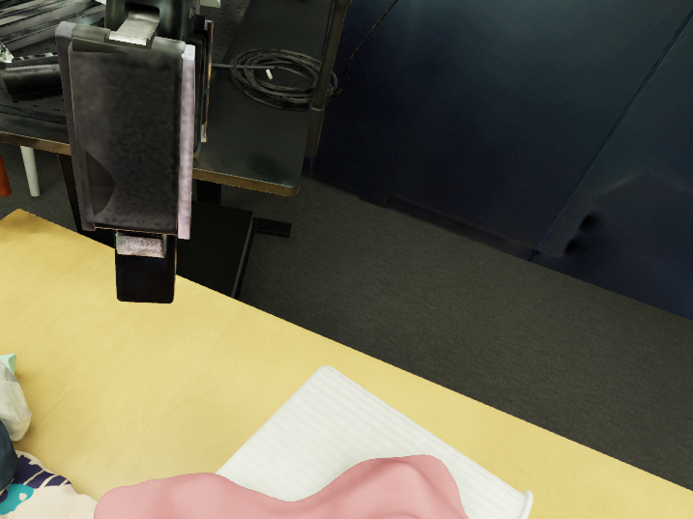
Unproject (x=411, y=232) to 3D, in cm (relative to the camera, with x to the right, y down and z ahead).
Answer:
(28.5, -11.7, 210.3)

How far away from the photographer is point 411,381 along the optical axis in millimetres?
673

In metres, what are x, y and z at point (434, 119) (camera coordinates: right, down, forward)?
(0.338, -0.535, 1.852)

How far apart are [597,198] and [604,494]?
1503 mm

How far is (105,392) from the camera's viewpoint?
0.57 meters

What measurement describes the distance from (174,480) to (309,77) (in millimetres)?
767

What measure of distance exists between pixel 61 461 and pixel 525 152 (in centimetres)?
176.0

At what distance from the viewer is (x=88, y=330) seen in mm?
626

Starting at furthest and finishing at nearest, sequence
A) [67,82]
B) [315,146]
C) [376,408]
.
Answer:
[315,146] > [376,408] > [67,82]

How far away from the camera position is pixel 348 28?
173.5 cm

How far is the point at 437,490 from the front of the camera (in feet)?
0.83

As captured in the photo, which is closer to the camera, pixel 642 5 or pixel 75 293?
pixel 75 293

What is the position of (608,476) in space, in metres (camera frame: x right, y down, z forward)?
(0.352, 0.292, 0.630)

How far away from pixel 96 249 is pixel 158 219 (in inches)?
25.58

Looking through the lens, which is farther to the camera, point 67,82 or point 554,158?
point 554,158

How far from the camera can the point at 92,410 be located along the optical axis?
55.4cm

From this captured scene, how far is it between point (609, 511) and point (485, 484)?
43.2 cm

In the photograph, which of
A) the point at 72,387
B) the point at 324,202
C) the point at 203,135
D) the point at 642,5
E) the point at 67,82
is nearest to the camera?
the point at 67,82

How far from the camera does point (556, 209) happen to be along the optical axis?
76.29 inches

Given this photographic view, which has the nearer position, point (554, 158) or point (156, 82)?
point (156, 82)

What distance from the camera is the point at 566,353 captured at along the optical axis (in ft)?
5.86

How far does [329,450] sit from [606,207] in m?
1.91

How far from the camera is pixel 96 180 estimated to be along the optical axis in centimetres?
14.3
